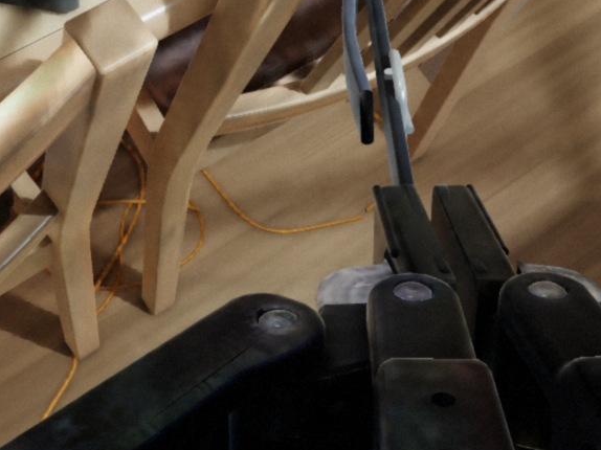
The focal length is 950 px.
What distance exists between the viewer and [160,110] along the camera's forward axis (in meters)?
0.91

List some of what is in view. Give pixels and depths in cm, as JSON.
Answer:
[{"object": "power cord", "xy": [111, 289], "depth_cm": 128.0}]

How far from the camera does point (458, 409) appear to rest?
0.309 ft

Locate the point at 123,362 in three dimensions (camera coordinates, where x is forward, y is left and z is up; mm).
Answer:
(1256, 233, -180)

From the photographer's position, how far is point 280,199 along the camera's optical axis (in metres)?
1.37

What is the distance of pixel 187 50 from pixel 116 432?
834 millimetres

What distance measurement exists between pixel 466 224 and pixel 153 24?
0.44m

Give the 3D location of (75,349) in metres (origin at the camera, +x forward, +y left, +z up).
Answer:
(1.190, 0.279, -0.154)

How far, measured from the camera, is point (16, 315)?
1246 mm

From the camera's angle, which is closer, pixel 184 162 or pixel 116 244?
pixel 184 162

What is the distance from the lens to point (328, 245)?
136.7cm

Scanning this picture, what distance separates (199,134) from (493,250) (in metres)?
0.63

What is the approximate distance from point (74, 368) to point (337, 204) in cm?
43.5

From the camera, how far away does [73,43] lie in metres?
0.43

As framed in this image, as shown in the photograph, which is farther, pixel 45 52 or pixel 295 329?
pixel 45 52

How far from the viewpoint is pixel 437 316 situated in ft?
0.39

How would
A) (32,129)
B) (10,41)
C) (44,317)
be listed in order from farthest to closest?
1. (44,317)
2. (10,41)
3. (32,129)

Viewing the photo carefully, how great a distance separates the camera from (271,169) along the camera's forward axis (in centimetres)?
138.5
